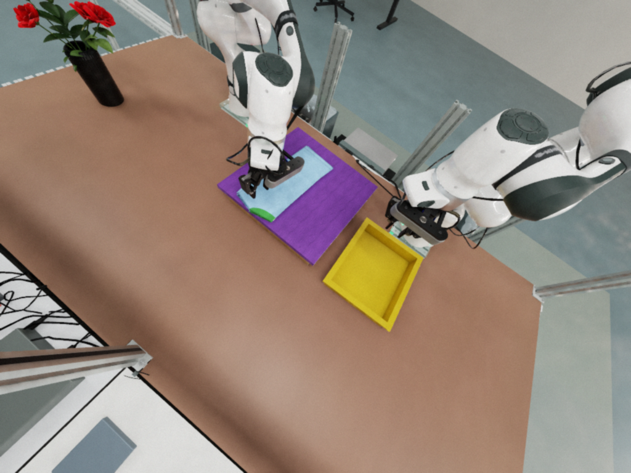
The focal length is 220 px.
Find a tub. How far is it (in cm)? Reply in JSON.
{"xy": [359, 279], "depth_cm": 88.4}
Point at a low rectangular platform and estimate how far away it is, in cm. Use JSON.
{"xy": [302, 234], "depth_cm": 79.7}
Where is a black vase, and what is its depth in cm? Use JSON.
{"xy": [93, 61], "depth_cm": 82.6}
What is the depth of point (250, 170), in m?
0.59
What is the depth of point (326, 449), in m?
0.65
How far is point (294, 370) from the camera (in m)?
0.71
